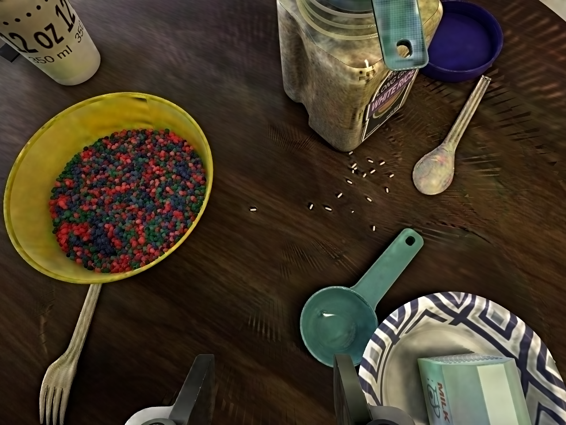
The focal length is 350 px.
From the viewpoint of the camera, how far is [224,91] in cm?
39.5

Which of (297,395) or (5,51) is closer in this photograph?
(297,395)

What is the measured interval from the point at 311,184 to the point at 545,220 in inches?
8.67

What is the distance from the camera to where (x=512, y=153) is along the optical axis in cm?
35.2

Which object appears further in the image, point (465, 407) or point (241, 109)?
point (241, 109)

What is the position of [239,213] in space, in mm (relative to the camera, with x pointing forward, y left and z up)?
(350, 43, -1)

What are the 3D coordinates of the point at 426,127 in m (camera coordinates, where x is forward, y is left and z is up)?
(0.366, -0.148, 0.088)

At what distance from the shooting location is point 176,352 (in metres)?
0.31

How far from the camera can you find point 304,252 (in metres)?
0.33

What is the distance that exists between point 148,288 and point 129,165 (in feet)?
0.39

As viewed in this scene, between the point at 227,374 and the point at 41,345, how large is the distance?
0.17m

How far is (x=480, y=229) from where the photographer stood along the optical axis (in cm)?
33.0

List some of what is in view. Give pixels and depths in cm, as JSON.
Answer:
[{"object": "yellow bowl", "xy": [72, 136], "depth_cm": 33.5}, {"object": "small colorful pellets", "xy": [100, 204], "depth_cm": 31.8}, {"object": "teal scoop", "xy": [346, 328], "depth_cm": 30.8}, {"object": "utensil", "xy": [59, 370], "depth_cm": 30.1}, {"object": "light spoon", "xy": [437, 163], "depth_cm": 34.1}]

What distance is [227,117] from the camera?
38.4cm

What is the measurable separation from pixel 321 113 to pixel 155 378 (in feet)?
0.91

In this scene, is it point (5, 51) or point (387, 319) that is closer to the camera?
point (387, 319)

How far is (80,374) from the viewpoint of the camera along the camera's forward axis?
12.29 inches

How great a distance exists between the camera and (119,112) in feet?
1.11
